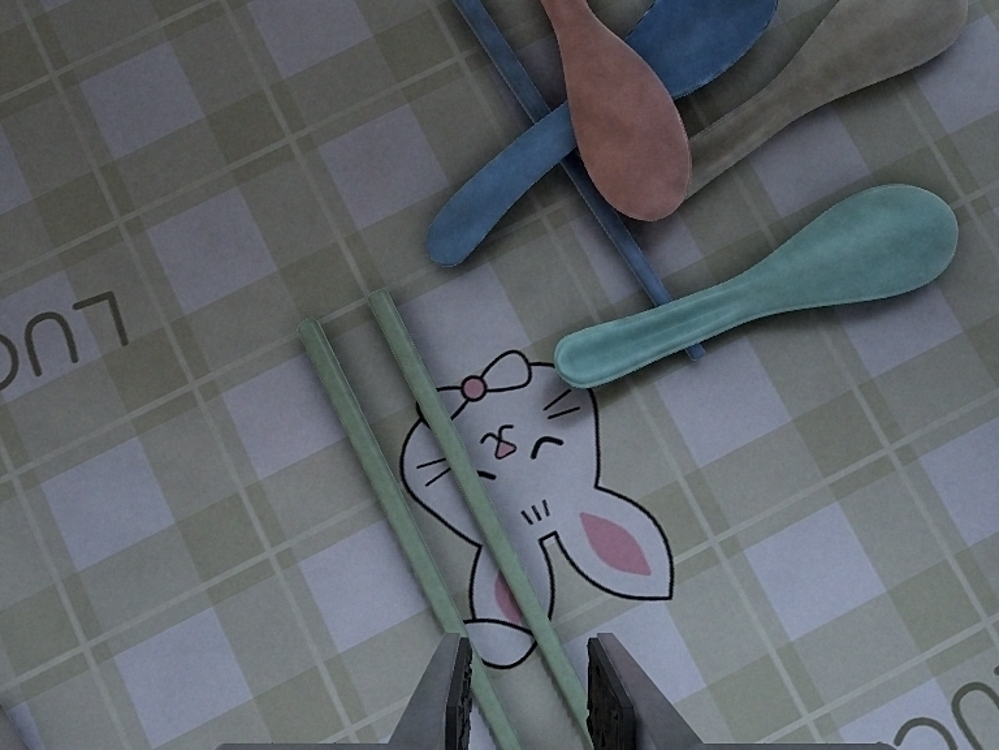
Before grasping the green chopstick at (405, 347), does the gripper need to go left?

Yep.

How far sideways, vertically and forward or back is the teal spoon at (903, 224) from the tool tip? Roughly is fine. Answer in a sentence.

The end effector reaches the teal spoon at (903, 224) with its fingertips after moving 0.12m right, 0.13m up and 0.05m forward.

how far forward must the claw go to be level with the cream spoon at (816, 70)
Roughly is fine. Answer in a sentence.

Along where the gripper points, the separation between its tips and the cream spoon at (816, 70) is 0.06m.

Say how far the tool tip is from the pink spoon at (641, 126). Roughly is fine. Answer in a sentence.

The pink spoon at (641, 126) sits 0.16m from the gripper's fingertips.

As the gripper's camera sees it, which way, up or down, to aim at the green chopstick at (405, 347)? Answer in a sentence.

To line up on the green chopstick at (405, 347), the camera view shows the gripper should go up.

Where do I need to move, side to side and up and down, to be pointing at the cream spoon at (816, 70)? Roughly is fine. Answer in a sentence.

The alignment correction needed for the cream spoon at (816, 70) in the gripper frame is 0.10m right and 0.18m up.

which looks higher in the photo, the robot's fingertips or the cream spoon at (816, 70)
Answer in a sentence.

In the photo, the cream spoon at (816, 70) appears higher than the robot's fingertips.

